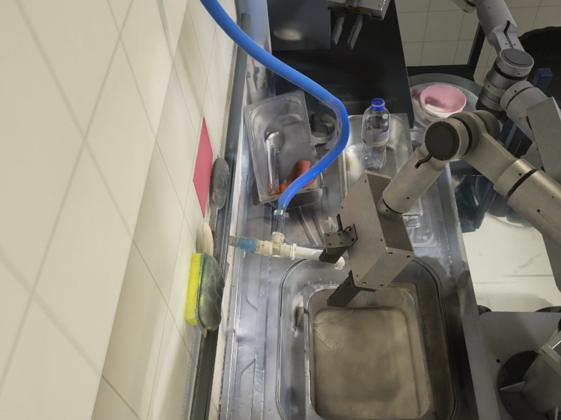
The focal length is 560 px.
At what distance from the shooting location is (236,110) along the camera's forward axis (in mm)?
1187

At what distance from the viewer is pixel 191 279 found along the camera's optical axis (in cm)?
86.0

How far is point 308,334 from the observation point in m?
1.250

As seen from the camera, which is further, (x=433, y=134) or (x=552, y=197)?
(x=433, y=134)

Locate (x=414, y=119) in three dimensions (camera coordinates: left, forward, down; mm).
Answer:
(-384, 1618, -260)

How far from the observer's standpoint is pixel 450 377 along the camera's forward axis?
1141 millimetres

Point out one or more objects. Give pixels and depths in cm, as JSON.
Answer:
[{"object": "pink bowl", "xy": [446, 95], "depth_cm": 216.3}, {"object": "clear bottle", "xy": [371, 142], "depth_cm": 133.6}, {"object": "steel cutlery", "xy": [277, 145], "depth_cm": 152.4}, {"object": "blue hose", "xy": [247, 44], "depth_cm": 84.8}, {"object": "steel rectangular container", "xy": [342, 372], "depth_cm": 127.3}, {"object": "pipe tap", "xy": [275, 244], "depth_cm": 102.1}]

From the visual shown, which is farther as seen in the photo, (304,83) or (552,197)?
(304,83)

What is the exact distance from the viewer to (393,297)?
133.9 centimetres

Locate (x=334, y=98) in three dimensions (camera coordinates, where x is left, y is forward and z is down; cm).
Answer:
(-9.6, 100.5, -20.0)

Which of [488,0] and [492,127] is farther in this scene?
[488,0]

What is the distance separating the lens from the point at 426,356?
1199 mm

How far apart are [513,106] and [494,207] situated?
49.66 inches

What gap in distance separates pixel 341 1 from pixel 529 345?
1167mm

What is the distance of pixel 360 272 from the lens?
0.748 meters

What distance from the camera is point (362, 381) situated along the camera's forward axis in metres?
1.257

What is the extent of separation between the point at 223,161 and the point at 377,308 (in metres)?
0.564

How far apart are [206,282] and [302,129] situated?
78.3cm
